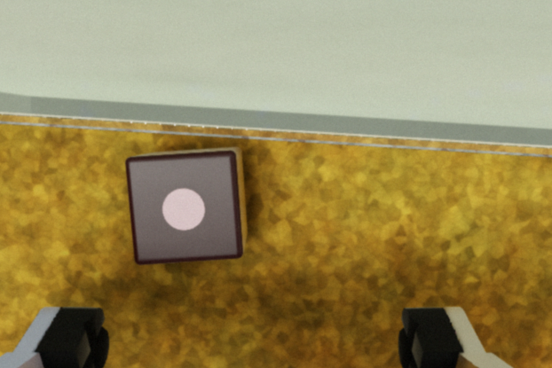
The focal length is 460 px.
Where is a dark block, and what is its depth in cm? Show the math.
Pixel: (180, 210)
Opposite edges: (129, 210), (244, 201)
Apparent span = √((244 − 129)² + (210 − 201)²) = 115 px
Actual span ≈ 3.8 cm
Distance = focal length × actual span ÷ apparent span = 460 × 3.8 ÷ 115 = 15.2 cm
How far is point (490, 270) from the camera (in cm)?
19.1
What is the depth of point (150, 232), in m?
0.15
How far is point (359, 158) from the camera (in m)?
0.19
